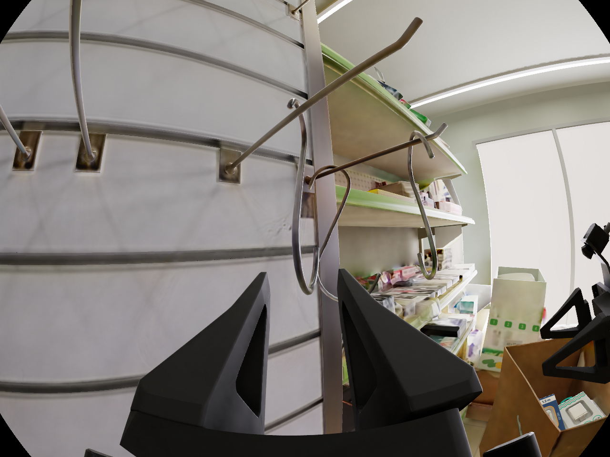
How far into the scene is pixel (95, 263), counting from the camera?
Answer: 13.3cm
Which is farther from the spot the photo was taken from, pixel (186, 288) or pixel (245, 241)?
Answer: pixel (245, 241)
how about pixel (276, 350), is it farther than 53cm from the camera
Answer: no
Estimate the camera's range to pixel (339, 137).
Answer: 76.4cm
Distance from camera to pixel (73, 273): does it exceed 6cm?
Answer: yes
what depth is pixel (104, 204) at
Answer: 14.2cm
